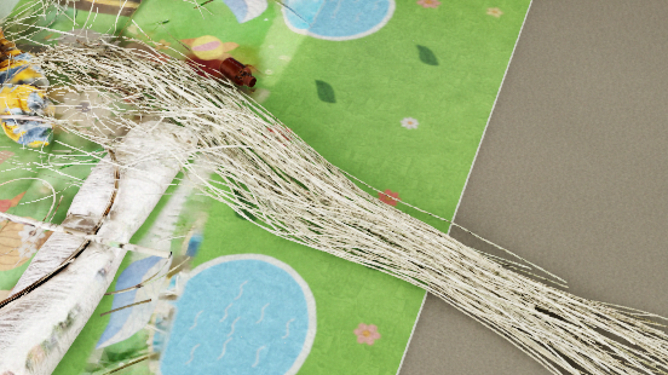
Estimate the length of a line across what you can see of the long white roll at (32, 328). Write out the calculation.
Actual size ≈ 12.6 cm
Edge pixels: (3, 306), (65, 353)
Size in pixels = √((65 - 3)² + (353 - 306)²) = 78 px
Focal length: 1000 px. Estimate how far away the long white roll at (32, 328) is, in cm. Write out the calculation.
Depth = focal length · actual size / size in pixels = 1000 · 12.6 / 78 = 161.5 cm
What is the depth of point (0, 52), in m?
2.217
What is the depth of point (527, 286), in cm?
173.4
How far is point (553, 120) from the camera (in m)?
2.169
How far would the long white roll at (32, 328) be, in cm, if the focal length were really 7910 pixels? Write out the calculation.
Depth = focal length · actual size / size in pixels = 7910 · 12.6 / 78 = 1277.8 cm
